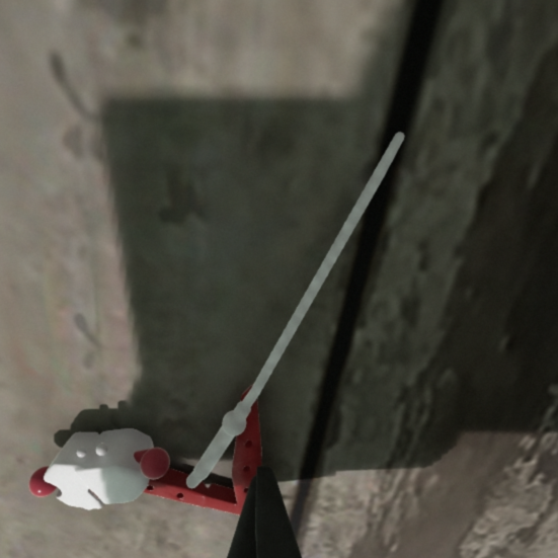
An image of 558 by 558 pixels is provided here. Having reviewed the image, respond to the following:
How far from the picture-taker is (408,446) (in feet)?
0.317

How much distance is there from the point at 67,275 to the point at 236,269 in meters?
0.032

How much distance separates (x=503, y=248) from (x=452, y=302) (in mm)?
13

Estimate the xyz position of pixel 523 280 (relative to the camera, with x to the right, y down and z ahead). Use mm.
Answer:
(46, 0, 77)

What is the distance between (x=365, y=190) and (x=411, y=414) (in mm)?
54

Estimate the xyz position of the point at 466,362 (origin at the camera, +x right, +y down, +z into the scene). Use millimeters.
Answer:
(39, 17, 85)

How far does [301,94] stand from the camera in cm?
6.1

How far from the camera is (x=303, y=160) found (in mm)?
65

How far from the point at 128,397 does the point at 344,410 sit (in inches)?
1.89

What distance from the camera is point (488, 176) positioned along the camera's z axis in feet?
0.222

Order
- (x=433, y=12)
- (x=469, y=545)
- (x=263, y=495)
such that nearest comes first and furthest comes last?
(x=433, y=12)
(x=263, y=495)
(x=469, y=545)

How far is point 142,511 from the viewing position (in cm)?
10.5

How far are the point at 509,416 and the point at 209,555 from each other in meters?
0.089

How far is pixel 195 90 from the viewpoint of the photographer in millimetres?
60

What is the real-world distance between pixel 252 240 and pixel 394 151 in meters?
0.028

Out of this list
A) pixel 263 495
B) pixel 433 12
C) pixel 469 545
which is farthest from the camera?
pixel 469 545

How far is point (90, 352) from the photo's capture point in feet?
0.267

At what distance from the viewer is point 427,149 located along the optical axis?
6.5cm

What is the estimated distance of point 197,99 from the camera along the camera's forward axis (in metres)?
0.060

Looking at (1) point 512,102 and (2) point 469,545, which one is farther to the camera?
(2) point 469,545

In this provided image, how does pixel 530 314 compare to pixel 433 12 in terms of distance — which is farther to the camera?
pixel 530 314

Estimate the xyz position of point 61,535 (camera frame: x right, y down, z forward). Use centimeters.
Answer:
(-6.0, 7.0, 10.9)
